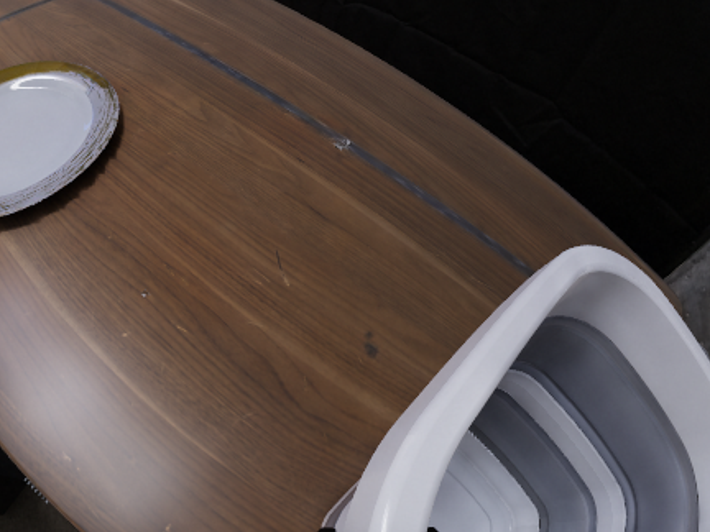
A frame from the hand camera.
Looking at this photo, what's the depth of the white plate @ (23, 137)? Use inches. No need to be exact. 13
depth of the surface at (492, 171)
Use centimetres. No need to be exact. 58
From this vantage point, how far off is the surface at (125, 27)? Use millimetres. 480
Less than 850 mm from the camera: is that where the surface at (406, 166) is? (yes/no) yes
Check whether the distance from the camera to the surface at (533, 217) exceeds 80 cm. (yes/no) no
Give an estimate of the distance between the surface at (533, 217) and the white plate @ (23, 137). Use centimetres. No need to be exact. 66
